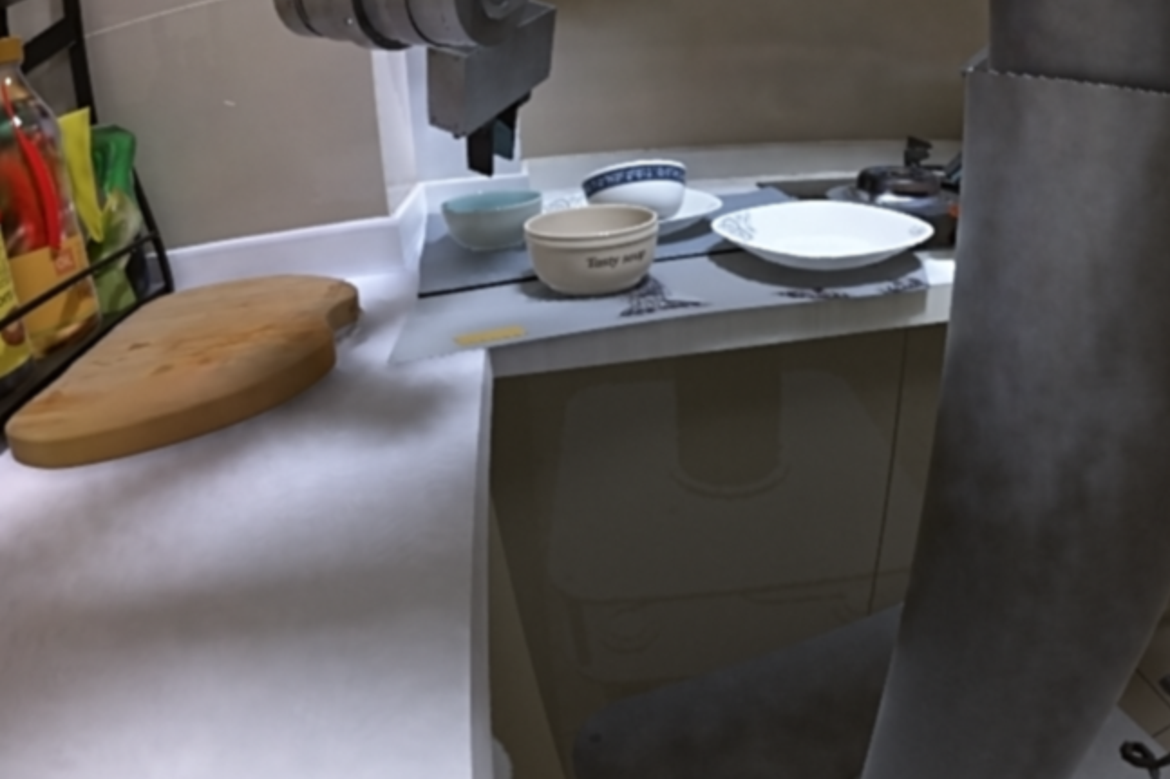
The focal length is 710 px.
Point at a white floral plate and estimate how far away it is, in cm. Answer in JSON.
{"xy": [832, 244], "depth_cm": 72.9}
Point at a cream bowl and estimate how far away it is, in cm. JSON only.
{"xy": [559, 255], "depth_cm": 59.7}
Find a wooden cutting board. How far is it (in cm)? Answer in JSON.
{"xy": [198, 366], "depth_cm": 45.0}
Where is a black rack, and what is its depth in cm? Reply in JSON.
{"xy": [53, 366], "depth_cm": 44.0}
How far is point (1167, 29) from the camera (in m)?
0.192
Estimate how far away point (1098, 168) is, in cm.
21.7
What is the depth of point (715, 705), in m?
0.661
